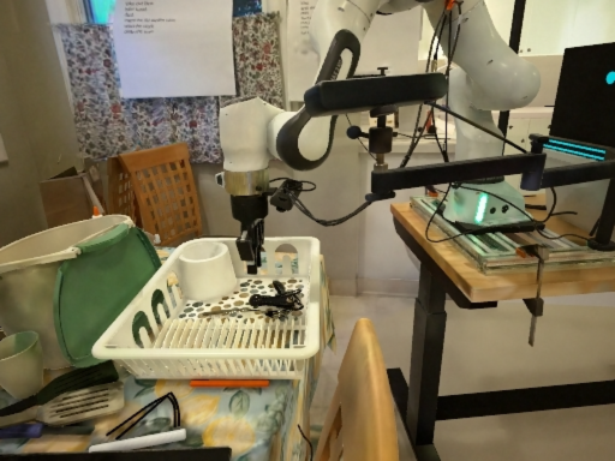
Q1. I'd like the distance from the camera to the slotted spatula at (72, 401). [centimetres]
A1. about 61.1 centimeters

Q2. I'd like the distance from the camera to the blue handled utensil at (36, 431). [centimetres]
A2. about 55.9 centimeters

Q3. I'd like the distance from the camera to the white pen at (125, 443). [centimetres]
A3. about 53.7 centimeters

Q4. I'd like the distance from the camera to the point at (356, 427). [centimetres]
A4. about 37.6 centimeters

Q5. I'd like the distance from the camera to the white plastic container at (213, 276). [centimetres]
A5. about 88.8 centimeters

